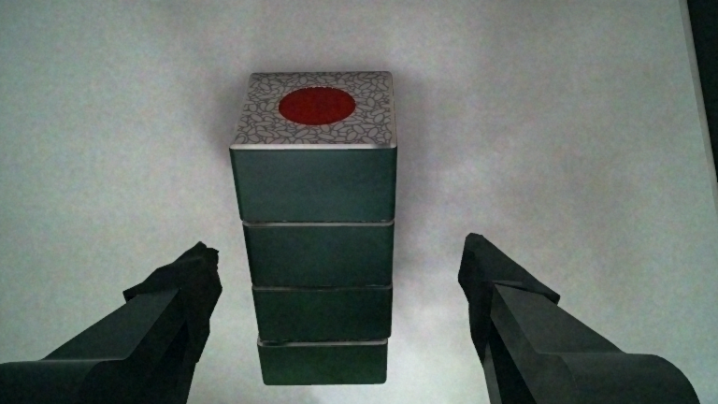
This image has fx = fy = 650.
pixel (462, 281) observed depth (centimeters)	17.2
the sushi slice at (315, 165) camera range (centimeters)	14.5
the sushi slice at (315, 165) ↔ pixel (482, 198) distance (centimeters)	7.2
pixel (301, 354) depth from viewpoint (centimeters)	18.8
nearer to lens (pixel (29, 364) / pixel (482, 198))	pixel (29, 364)
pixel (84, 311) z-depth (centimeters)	22.9
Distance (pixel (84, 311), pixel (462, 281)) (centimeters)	13.7
